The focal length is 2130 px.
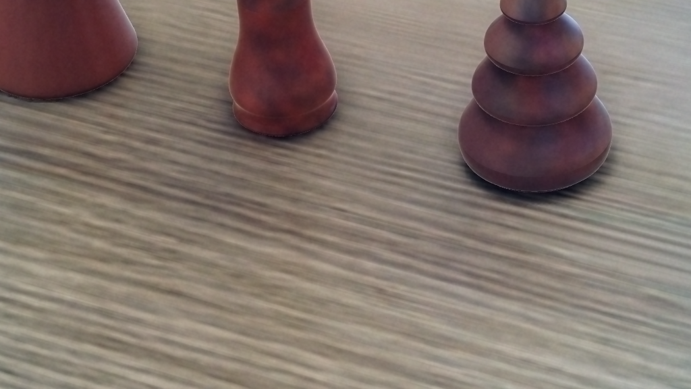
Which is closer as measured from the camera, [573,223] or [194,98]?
[573,223]

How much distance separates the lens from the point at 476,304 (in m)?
0.445

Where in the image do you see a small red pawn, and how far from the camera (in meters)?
(280, 60), 0.483 meters

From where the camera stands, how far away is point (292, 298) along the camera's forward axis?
450 millimetres

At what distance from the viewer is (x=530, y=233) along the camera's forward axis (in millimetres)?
462

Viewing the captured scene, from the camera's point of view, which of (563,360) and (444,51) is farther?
(444,51)

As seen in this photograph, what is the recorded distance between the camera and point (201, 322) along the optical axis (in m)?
0.446

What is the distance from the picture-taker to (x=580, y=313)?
441mm

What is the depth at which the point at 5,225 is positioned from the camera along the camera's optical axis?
47.5 centimetres

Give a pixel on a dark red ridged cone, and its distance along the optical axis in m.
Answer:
(542,92), 0.459 m

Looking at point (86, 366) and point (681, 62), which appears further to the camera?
point (681, 62)

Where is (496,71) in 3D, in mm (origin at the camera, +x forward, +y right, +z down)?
(463, 33, -27)

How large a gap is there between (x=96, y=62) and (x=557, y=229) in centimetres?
12.2

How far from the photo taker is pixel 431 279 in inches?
17.80

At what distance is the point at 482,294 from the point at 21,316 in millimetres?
98

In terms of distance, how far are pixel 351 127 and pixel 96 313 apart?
0.265 feet

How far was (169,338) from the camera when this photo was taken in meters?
0.443

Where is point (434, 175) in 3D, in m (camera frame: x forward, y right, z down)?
(0.479, 0.020, -0.004)
